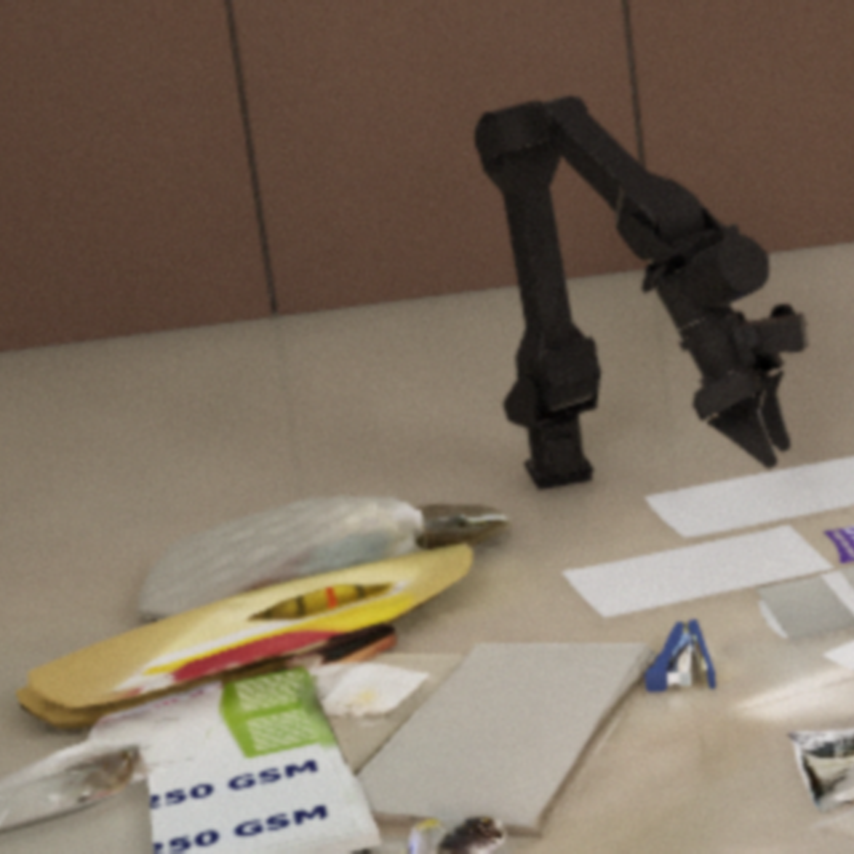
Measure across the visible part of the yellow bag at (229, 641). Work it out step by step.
True span ~ 44.4 cm
Edge pixels: (25, 709), (471, 561)
Span in pixels = sqrt((471 - 25)**2 + (709 - 561)**2) = 470 px
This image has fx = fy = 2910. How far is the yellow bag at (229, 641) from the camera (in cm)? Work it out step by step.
Distance = focal length * true span / span in pixels = 2910 * 44.4 / 470 = 274.9 cm
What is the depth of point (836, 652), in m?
2.580
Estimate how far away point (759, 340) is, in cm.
277.2
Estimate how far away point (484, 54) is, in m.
3.720
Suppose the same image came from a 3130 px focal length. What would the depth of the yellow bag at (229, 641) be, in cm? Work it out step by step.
Distance = focal length * true span / span in pixels = 3130 * 44.4 / 470 = 295.7 cm
